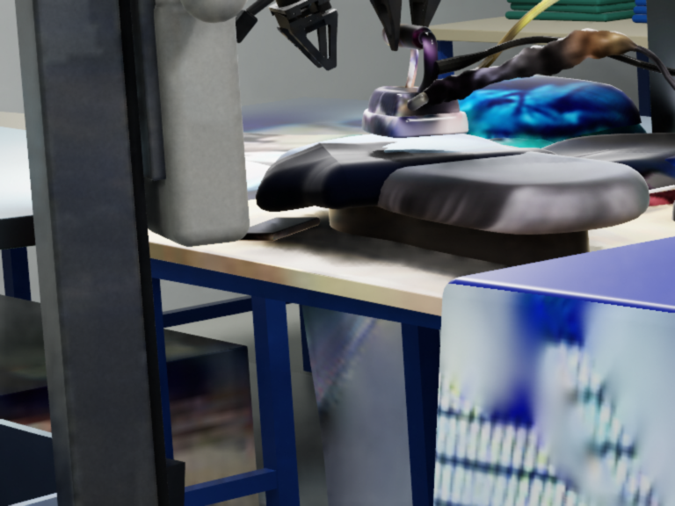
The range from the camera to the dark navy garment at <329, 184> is 327 centimeters.
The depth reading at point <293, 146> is 458 centimeters.
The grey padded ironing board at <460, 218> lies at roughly 310 centimeters from the camera.
